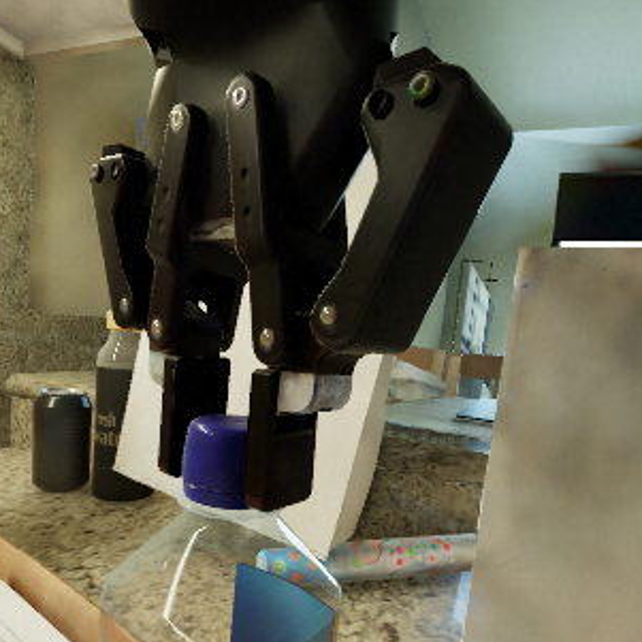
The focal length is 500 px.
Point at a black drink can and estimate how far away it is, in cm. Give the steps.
Pixel: (60, 408)
Opposite edges: (61, 388), (61, 492)
Apparent span = 492 - 388 = 104 px
Real span ~ 12.4 cm
Depth = focal length * real span / apparent span = 500 * 12.4 / 104 = 59.6 cm
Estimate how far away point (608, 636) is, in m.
0.17
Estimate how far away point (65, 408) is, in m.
0.59
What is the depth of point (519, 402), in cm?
17.9
